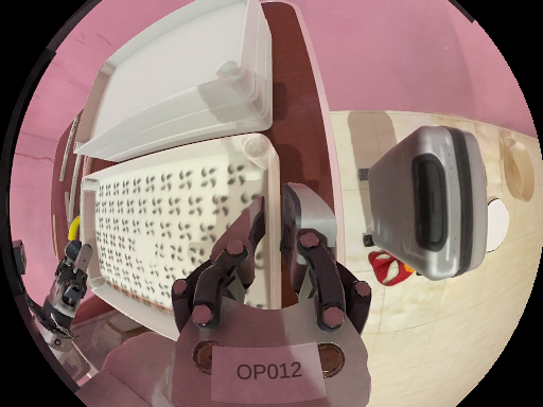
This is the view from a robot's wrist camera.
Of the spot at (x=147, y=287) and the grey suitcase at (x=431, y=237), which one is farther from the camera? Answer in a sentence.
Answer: Given the grey suitcase at (x=431, y=237) and the spot at (x=147, y=287), the farther one from the lens is the grey suitcase at (x=431, y=237).
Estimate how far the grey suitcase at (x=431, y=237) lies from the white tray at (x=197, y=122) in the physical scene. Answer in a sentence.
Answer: A string stretched from the white tray at (x=197, y=122) to the grey suitcase at (x=431, y=237) would measure 42.5 cm.
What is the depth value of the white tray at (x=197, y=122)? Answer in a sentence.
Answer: The white tray at (x=197, y=122) appears at a camera distance of 17.0 cm.
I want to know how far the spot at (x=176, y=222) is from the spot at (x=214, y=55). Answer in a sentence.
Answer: Going straight from the spot at (x=176, y=222) to the spot at (x=214, y=55) covers 17.3 cm.
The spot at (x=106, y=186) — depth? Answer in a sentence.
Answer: The spot at (x=106, y=186) lies at roughly 20.5 cm from the camera.
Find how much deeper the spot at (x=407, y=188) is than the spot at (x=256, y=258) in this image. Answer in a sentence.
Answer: Compared with the spot at (x=256, y=258), the spot at (x=407, y=188) is farther from the lens by 21.2 cm.
